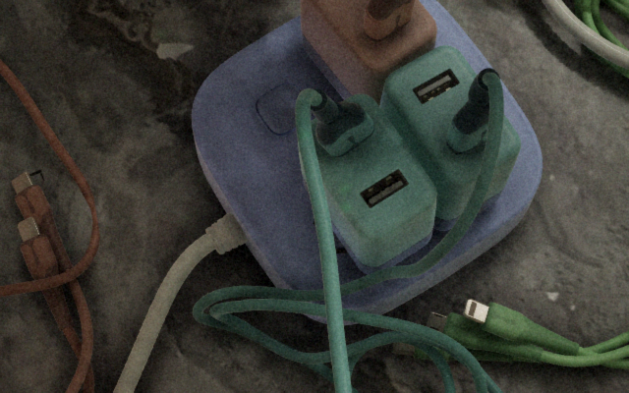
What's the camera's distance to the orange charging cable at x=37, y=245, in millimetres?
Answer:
409 mm
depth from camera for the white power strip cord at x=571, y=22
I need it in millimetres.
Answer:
432 mm
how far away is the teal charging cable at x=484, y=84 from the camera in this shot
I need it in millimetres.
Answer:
314 mm
